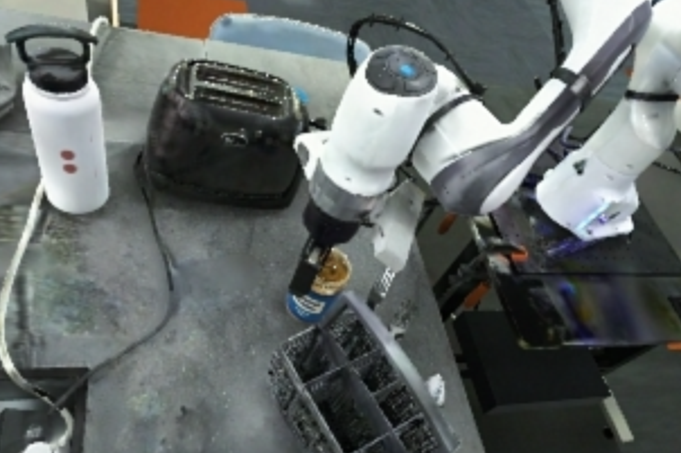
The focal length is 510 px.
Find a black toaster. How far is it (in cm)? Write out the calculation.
Location: (219, 134)
Edge pixels: (217, 205), (251, 70)
Apparent size = sqrt((251 - 217)**2 + (205 - 70)**2) = 139 px
Real size ~ 22.5 cm
Distance from the camera = focal length * real size / apparent size = 510 * 22.5 / 139 = 82.6 cm
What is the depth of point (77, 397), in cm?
64.5
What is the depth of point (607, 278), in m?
1.053
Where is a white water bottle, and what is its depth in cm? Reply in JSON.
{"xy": [66, 161], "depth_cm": 70.1}
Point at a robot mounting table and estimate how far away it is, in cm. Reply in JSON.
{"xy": [637, 300], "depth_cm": 103.9}
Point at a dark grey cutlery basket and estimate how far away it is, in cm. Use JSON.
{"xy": [343, 382], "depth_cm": 67.3}
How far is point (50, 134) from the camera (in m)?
0.662
